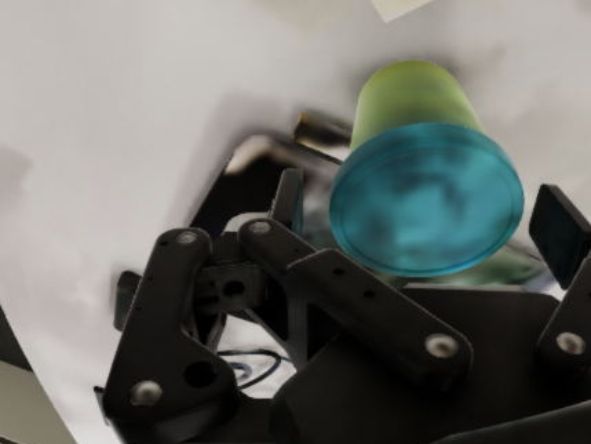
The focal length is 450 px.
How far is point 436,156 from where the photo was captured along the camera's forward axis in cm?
13.6

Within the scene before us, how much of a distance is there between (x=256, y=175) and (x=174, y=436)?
184mm

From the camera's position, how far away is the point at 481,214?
6.01 inches

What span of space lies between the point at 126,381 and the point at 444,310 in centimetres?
6.4

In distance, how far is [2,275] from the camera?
0.376 metres

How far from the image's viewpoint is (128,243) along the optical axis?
31.4cm

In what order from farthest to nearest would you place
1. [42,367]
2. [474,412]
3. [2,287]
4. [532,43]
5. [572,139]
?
[42,367] → [2,287] → [572,139] → [532,43] → [474,412]

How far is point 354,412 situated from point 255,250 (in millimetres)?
49

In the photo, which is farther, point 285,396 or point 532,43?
point 532,43

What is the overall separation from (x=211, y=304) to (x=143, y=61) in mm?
145

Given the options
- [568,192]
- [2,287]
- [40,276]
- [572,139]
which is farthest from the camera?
[2,287]

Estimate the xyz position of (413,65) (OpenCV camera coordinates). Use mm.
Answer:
(50, -69, 184)

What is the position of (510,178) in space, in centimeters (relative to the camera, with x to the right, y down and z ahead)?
(7.1, -1.5, 13.8)

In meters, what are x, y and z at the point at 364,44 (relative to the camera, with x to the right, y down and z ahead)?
(0.029, -0.079, 0.189)

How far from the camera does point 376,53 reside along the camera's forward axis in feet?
0.628

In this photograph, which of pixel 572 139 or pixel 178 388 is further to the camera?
pixel 572 139

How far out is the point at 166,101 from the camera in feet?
0.730

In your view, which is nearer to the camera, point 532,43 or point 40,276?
point 532,43

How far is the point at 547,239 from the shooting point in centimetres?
13.9

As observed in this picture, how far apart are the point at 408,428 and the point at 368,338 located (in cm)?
1.9

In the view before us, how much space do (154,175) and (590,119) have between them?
24.8 cm

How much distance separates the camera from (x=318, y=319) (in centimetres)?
9.9

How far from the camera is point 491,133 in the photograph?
214 millimetres
